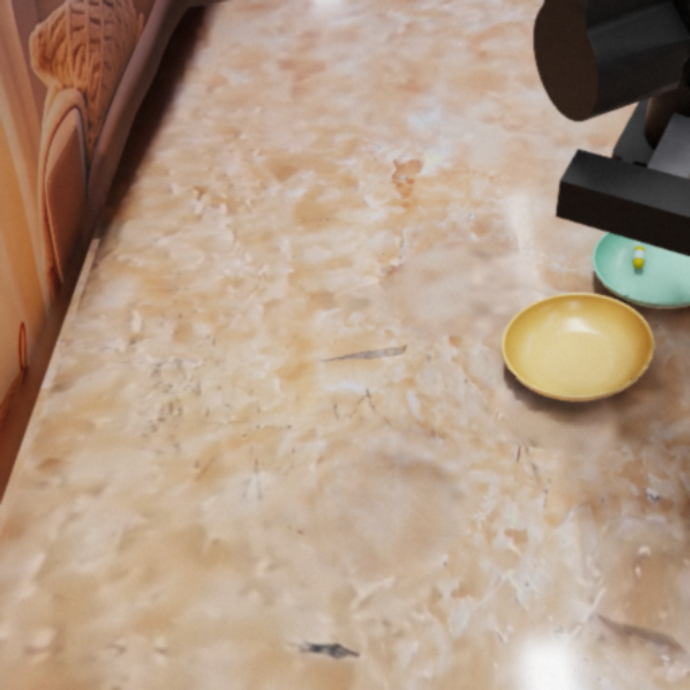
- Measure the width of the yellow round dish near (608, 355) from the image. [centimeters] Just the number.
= 9.9
